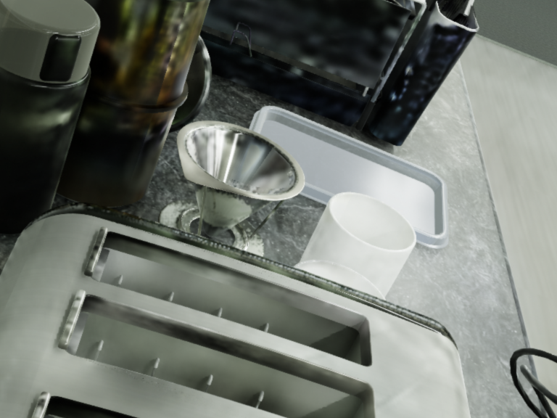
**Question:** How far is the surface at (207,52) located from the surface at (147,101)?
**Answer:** They're about 0.182 meters apart.

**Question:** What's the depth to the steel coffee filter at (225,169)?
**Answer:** The depth is 0.824 meters.

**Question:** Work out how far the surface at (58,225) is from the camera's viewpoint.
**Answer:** I'd say 0.455 meters.

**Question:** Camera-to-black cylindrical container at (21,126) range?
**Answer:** About 0.666 meters.

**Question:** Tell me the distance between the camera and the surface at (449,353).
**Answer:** Somewhere near 0.484 meters.

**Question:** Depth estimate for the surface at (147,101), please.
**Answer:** Approximately 0.747 meters.

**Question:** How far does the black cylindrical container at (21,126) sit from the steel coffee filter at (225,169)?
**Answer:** It's about 0.209 meters.

